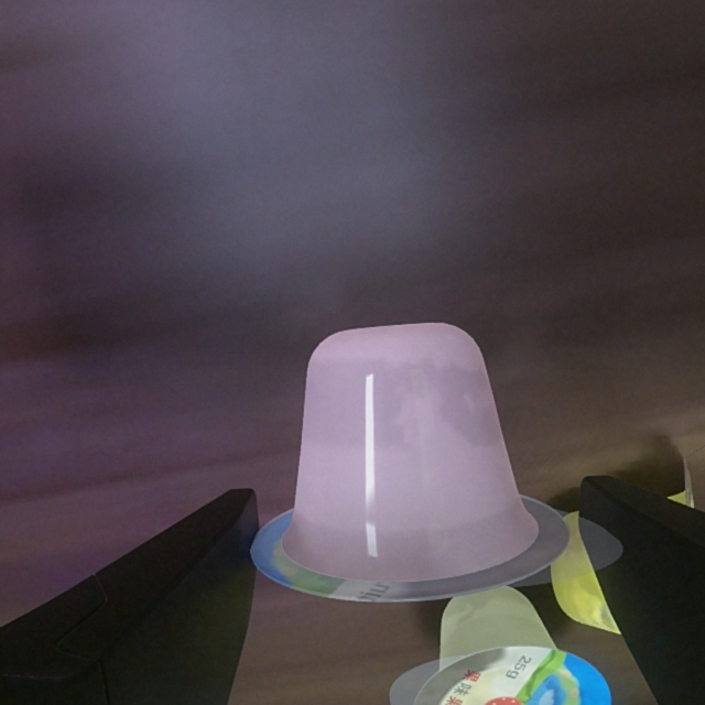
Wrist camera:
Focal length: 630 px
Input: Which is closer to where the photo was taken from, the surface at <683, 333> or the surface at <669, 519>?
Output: The surface at <669, 519>
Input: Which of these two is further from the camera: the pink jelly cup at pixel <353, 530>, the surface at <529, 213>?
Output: The surface at <529, 213>
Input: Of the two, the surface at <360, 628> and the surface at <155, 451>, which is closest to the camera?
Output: The surface at <155, 451>
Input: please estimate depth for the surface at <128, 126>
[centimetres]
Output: 12.6 cm
